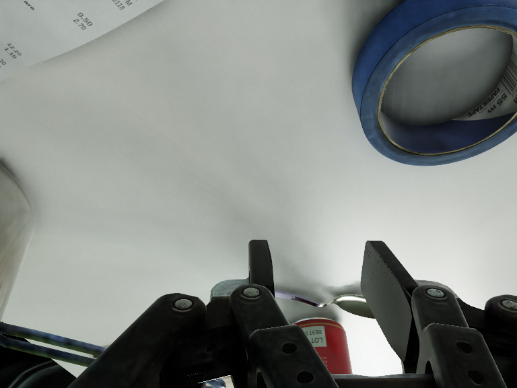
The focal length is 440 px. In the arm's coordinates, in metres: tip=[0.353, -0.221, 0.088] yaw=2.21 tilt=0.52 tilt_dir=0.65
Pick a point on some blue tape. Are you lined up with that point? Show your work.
Blue tape: pixel (412, 150)
Where the gripper would land: (291, 89)
Offset right in the picture ≈ 0.069 m
Offset up in the picture ≈ -0.021 m
Picture right, in the arm's axes = (cos(yaw), sin(yaw)) = (cos(2.21), sin(2.21)) = (-0.597, 0.803)
Picture up, in the arm's axes = (-sin(yaw), cos(yaw)) = (-0.803, -0.597)
Move = offset right × picture right + offset up × picture up = 0.069 × (-0.597, 0.803) + (-0.021) × (-0.803, -0.597) = (-0.024, 0.068) m
Goal = tip + move = (0.353, -0.221) + (-0.024, 0.068) = (0.329, -0.153) m
Distance to move = √((-0.024)² + 0.068²) = 0.072 m
Lined up (within 0.02 m)? 0.072 ≥ 0.02, so no
